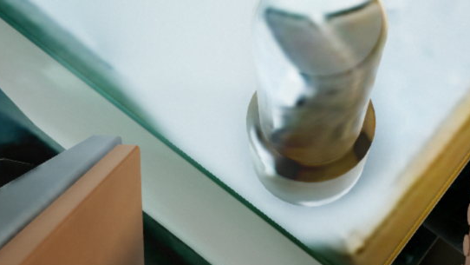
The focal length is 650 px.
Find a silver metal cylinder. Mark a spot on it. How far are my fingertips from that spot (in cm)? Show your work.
Where the fingertips would meet: at (301, 211), depth ≈ 9.9 cm
Silver metal cylinder: at (301, 82), depth ≈ 10.2 cm
Forward = object depth − fingertip depth = 10.2 − 9.9 = 0.3 cm
Right of the fingertips ≈ 0.0 cm
Down from the fingertips ≈ -2.0 cm
Distance = √(forward² + right² + down²) = √(0.3² + 0.0² + (-2.0)²) = 2.0 cm
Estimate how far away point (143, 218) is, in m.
0.392
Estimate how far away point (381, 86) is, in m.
0.167
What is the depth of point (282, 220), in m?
0.159
